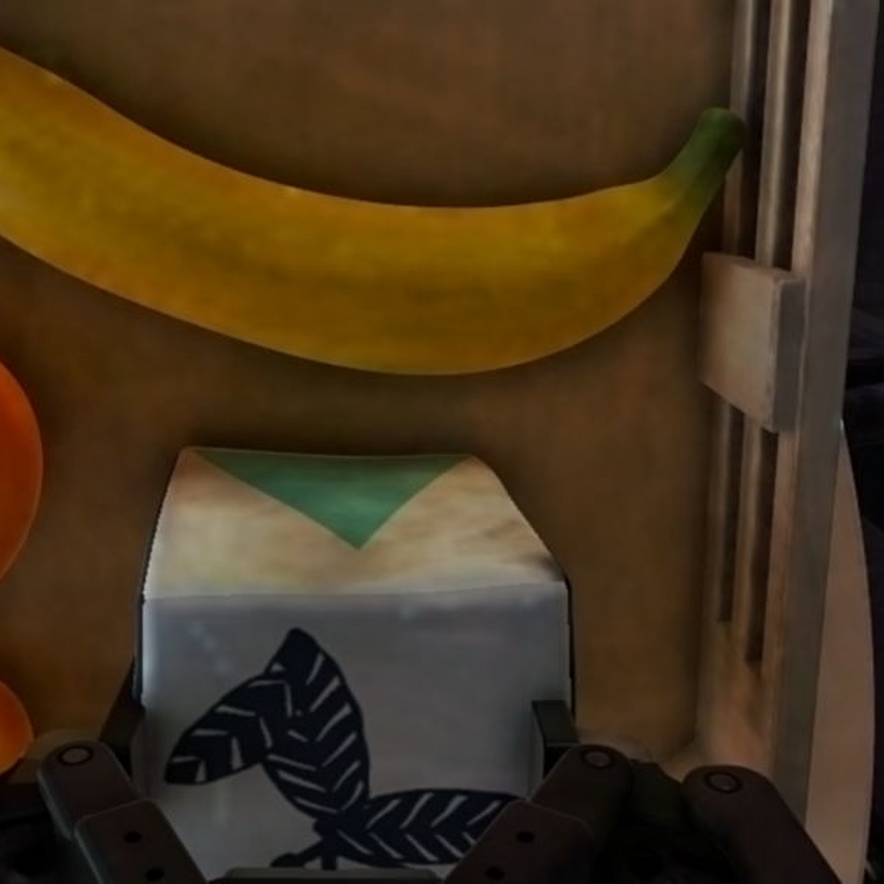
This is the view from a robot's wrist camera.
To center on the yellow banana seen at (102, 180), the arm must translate left.
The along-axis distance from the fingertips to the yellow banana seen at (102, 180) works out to 13mm.
